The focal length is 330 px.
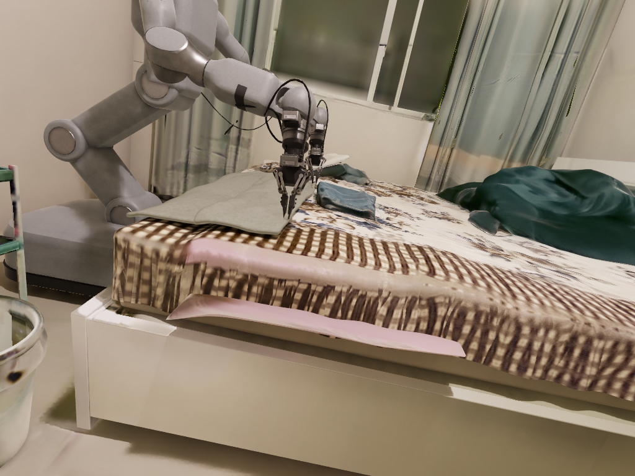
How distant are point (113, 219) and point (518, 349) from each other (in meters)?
1.399

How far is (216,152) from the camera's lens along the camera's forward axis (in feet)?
7.878

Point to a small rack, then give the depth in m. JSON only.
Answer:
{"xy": [12, 171], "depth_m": 0.835}

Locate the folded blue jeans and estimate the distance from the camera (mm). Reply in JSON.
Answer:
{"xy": [334, 193], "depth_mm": 1227}

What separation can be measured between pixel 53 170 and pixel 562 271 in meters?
2.501

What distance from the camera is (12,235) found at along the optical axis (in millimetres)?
1143

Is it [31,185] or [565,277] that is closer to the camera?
[565,277]

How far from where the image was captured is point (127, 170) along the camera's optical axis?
1.384m

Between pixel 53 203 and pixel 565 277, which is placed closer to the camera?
pixel 565 277

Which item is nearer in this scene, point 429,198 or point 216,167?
point 429,198

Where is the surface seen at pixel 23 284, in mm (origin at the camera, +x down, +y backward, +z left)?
(131, -937, 834)

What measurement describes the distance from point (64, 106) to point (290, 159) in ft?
6.204

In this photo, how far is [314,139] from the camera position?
57.43 inches

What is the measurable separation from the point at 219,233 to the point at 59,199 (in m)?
1.890

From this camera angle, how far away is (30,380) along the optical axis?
67.9 centimetres

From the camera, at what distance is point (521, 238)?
1510mm

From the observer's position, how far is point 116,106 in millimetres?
1196

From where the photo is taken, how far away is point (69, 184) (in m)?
2.059

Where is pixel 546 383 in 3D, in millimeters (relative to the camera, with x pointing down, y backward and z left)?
(327, -741, -513)
